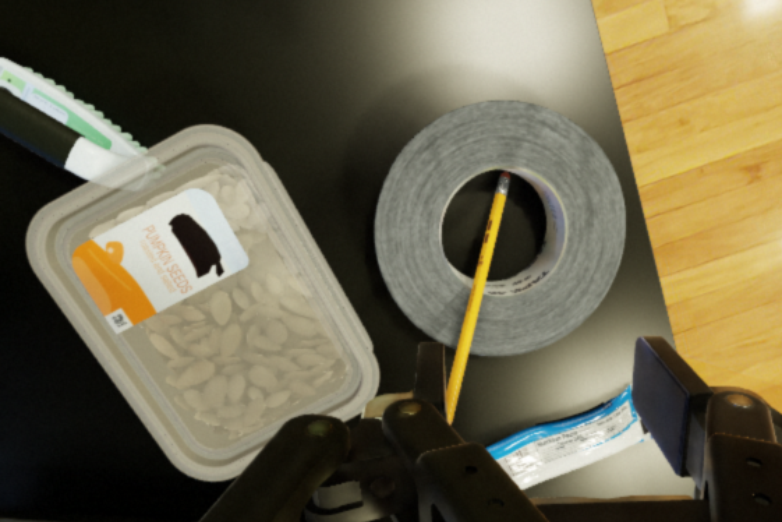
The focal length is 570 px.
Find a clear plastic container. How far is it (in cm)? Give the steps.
Location: (156, 247)
Edges: (102, 366), (316, 244)
Size in the image = √((316 - 102)² + (366 - 244)²) = 246 px
Physical size ≈ 14.6 cm
Depth = focal length · physical size / size in the image = 570 · 14.6 / 246 = 33.8 cm
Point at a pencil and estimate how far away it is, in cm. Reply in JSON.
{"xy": [476, 299], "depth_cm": 34.9}
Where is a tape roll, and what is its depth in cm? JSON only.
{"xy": [519, 310], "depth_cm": 36.2}
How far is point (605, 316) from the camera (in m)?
0.419
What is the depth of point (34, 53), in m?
0.351
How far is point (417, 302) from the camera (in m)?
0.358
